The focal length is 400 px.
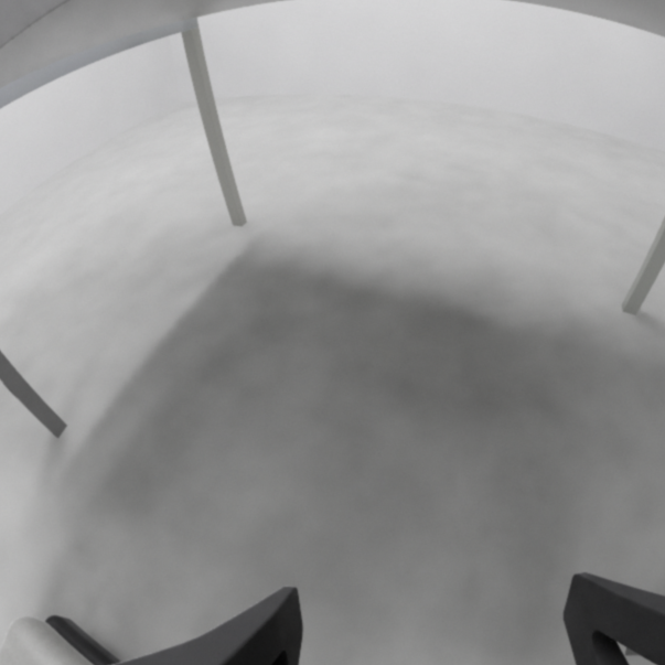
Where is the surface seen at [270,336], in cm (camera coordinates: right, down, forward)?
(-14.3, 1.0, 92.5)

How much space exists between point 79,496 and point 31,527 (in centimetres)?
15.3

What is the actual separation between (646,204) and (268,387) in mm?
1597

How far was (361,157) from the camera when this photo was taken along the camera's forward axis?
5.260 ft

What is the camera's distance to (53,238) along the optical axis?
58.17 inches

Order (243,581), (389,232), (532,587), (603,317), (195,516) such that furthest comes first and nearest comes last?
(389,232) > (603,317) > (195,516) > (243,581) > (532,587)

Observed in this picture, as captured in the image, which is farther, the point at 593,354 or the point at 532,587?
the point at 593,354

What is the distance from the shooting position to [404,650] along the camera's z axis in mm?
458

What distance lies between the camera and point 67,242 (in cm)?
142.5

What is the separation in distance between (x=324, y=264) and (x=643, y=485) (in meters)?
0.933

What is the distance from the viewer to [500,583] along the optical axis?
0.504 m

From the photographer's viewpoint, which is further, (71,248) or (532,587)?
(71,248)

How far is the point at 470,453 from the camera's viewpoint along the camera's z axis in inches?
26.39

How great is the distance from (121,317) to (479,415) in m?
0.952

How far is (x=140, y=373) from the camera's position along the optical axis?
2.921 ft

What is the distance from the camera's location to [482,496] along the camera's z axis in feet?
2.005

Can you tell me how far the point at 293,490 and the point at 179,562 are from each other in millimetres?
247

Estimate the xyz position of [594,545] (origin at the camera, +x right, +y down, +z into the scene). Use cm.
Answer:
(42.5, 36.4, 50.7)

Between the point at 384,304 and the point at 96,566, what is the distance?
847mm

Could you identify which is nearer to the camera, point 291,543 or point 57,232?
point 291,543

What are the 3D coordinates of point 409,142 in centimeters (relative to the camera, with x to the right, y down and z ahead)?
(33.5, -87.6, 169.5)

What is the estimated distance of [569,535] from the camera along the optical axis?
1.741ft

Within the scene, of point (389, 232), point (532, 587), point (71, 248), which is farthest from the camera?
point (71, 248)
